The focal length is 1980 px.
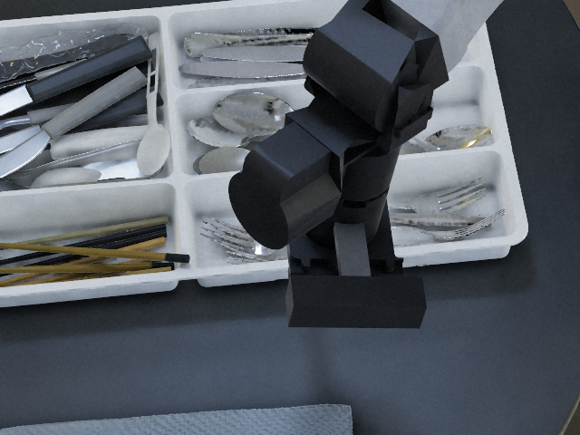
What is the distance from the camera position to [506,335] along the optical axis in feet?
5.230

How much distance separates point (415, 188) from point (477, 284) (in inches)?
4.07

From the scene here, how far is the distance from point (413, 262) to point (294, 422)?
0.178 m

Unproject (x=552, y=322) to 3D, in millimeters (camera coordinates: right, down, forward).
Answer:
(212, 85, 1601)

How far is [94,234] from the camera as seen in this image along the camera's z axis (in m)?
1.651

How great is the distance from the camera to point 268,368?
1581 mm

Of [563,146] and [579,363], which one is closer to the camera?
[579,363]

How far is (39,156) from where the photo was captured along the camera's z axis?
5.589 feet

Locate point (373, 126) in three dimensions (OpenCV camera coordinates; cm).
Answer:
(5.3, -5.8, 126.3)

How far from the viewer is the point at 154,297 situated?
5.320ft

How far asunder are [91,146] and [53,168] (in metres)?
0.037

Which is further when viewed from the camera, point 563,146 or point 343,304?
point 563,146

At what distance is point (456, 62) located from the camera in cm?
128.8

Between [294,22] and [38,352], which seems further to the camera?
[294,22]

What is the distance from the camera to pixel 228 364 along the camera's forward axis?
1.583 meters

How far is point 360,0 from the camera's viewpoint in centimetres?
127.1

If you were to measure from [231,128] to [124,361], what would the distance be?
238 mm

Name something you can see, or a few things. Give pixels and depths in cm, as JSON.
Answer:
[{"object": "fork", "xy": [425, 203], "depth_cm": 166.4}, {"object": "grey knife", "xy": [56, 128], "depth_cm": 167.8}, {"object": "chopstick", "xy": [129, 256], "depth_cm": 159.6}, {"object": "silver spoon", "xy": [245, 120], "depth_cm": 169.2}, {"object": "plastic spoon", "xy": [147, 154], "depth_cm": 167.5}]
